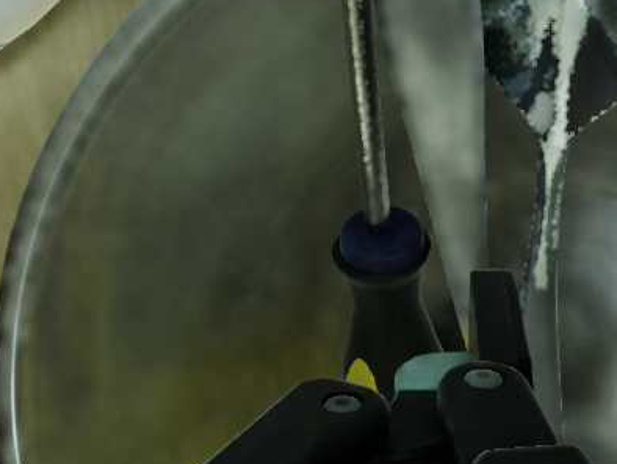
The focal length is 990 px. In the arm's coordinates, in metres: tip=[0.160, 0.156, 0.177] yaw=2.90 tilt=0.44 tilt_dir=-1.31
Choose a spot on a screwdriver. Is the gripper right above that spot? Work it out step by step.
Screwdriver: at (375, 273)
Where the gripper would land: (615, 291)
Gap right in the picture: about -0.053 m
Gap up in the picture: about 0.006 m
Picture right, in the arm's axes = (cos(yaw), sin(yaw)) = (cos(2.90), sin(2.90)) = (-0.971, 0.239)
Picture up, in the arm's axes = (-sin(yaw), cos(yaw)) = (-0.239, -0.971)
Move = gap right * picture right + gap up * picture up = -0.053 * (-0.971, 0.239) + 0.006 * (-0.239, -0.971) = (0.050, -0.018) m
Goal = tip + move = (0.160, 0.156) + (0.050, -0.018) = (0.210, 0.138) m
Distance to move = sqrt(0.050^2 + (-0.018)^2) = 0.053 m
Lined up (within 0.02 m)? 0.053 >= 0.02, so no
